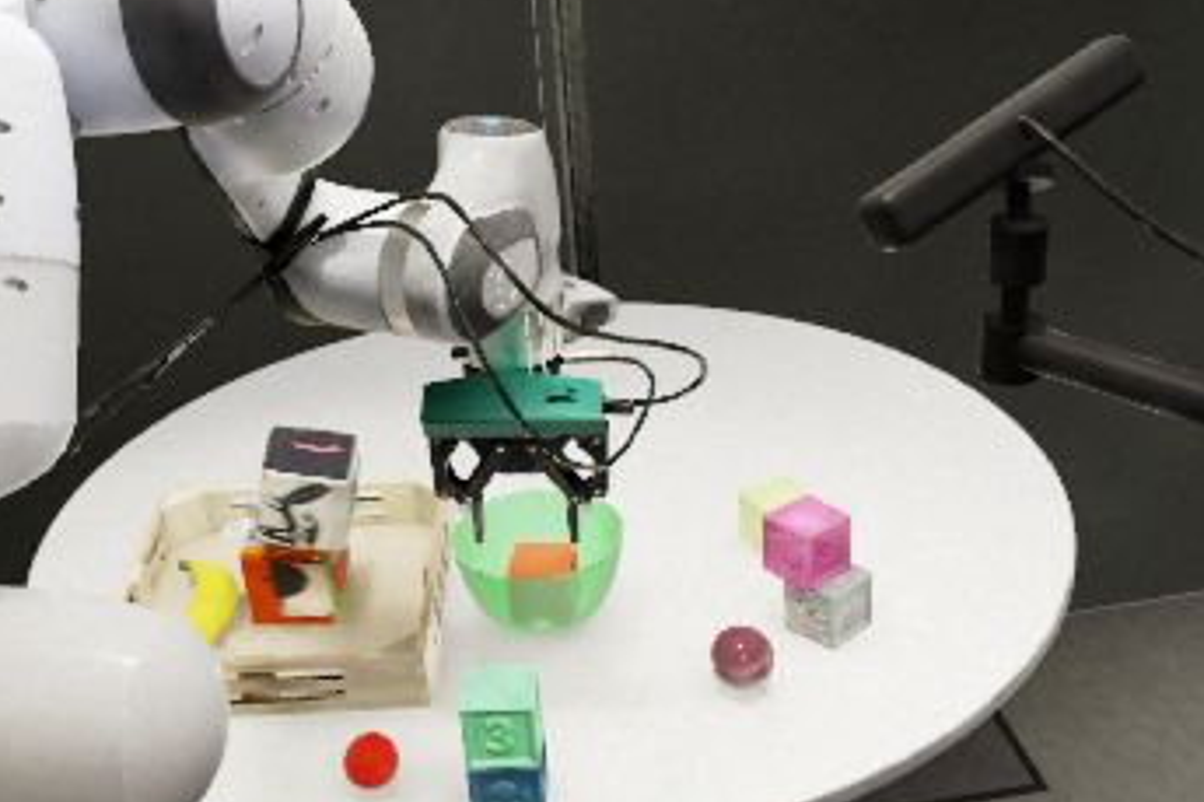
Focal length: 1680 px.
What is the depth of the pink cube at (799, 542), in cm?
138.7
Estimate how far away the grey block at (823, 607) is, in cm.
140.7
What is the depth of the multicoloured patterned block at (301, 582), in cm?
149.3
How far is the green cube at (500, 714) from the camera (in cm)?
123.1
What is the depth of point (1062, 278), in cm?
238.4
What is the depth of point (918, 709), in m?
1.337
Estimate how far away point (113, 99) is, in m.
0.752
